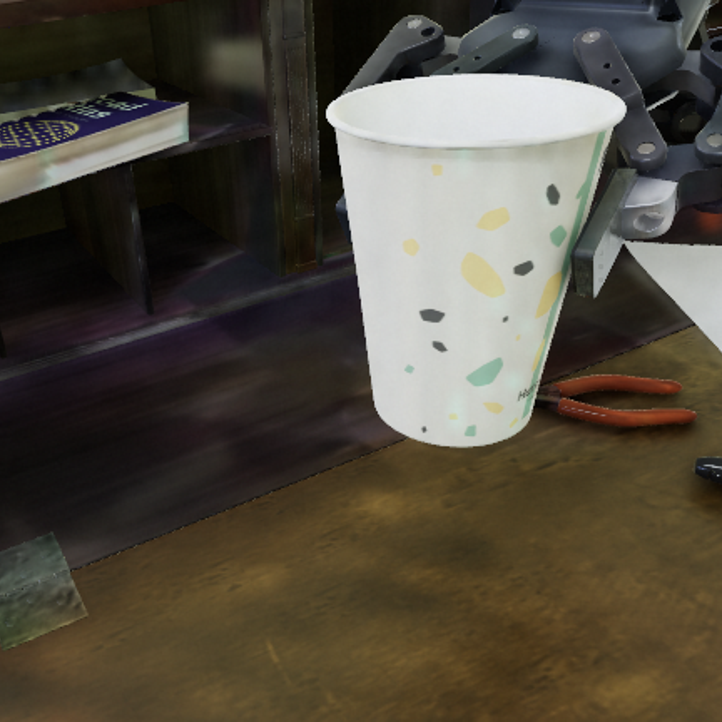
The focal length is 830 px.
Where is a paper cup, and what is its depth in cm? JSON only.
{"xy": [422, 174], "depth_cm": 23.8}
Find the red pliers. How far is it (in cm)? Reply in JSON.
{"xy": [602, 381], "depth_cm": 53.4}
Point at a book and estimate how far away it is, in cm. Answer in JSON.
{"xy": [44, 142], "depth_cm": 55.5}
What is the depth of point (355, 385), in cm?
56.8
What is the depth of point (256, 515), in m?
0.462
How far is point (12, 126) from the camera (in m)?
0.597
